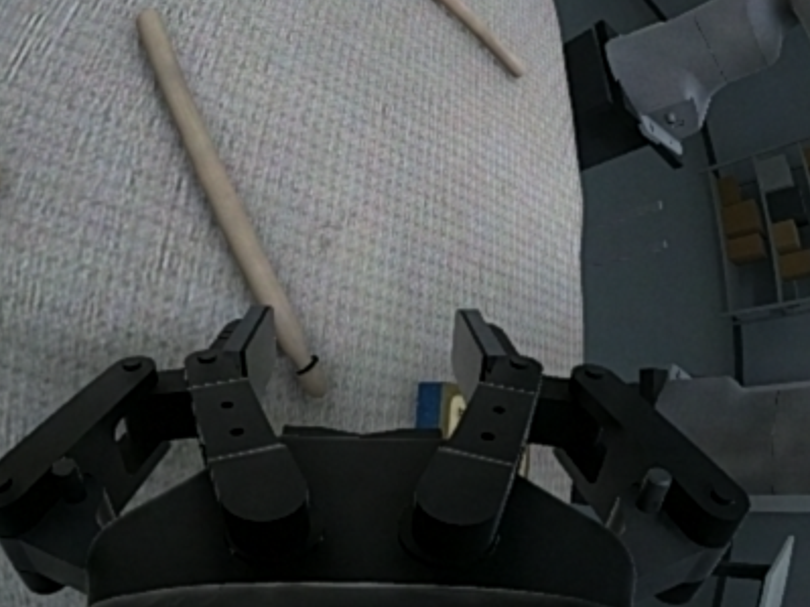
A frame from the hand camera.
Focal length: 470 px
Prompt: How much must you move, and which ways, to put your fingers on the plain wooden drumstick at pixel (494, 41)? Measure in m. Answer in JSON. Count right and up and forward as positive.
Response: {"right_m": 0.12, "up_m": 0.16, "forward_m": 0.29}

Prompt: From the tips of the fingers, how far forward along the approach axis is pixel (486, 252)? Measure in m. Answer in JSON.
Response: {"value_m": 0.19}

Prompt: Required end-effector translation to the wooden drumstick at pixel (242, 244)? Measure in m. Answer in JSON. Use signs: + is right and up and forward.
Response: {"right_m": -0.06, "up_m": 0.01, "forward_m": 0.08}

